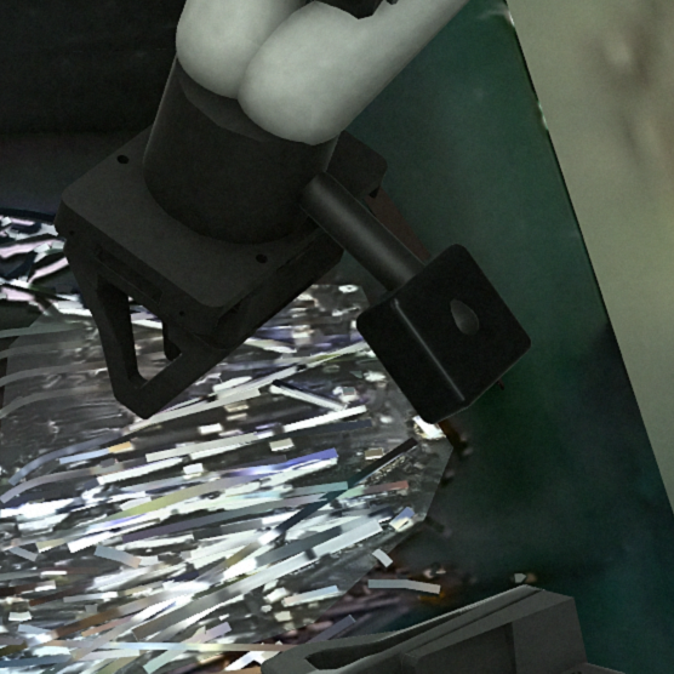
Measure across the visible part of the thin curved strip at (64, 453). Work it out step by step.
True size ≈ 4.8 cm
Edge pixels: (9, 478), (126, 426)
Size in the image = √((126 - 9)² + (478 - 426)²) = 128 px
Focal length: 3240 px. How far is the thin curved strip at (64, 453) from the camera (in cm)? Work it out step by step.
Distance = focal length × true size / size in the image = 3240 × 4.8 / 128 = 121.5 cm
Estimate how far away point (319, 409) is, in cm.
119.9
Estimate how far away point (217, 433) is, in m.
1.195
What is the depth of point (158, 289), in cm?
103.7
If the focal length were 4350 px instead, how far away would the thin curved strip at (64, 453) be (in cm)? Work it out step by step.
Distance = focal length × true size / size in the image = 4350 × 4.8 / 128 = 163.1 cm
